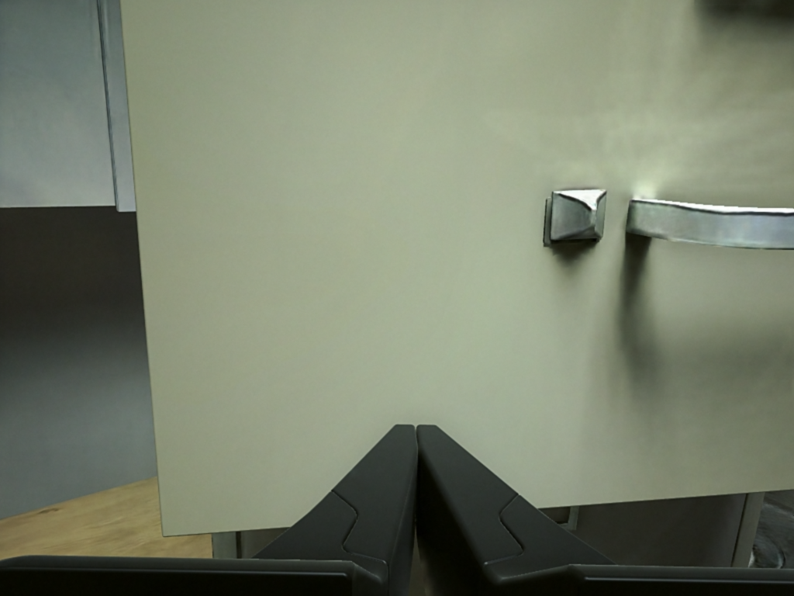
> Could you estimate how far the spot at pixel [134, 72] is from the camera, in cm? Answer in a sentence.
From where the picture was taken, the spot at pixel [134, 72] is about 11.9 cm away.
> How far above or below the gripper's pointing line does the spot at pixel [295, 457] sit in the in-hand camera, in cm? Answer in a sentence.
In the gripper's frame, the spot at pixel [295, 457] sits relative to its pointing line, up or down, at 2.2 cm down.
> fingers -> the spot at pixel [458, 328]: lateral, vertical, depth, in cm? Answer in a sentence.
For the tool tip to get to the spot at pixel [458, 328], move it 1.4 cm right, 1.3 cm up and 4.2 cm forward.
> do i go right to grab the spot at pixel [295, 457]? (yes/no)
No.
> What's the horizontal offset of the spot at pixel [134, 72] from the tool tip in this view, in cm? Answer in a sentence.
Measured sideways from the fingers, the position of the spot at pixel [134, 72] is 6.1 cm left.
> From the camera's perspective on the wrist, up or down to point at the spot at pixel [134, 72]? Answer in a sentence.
For pointing at the spot at pixel [134, 72], the required shift in the wrist image is up.
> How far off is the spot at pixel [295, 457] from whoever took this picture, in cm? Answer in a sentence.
Measured from the camera, the spot at pixel [295, 457] is 14.9 cm away.
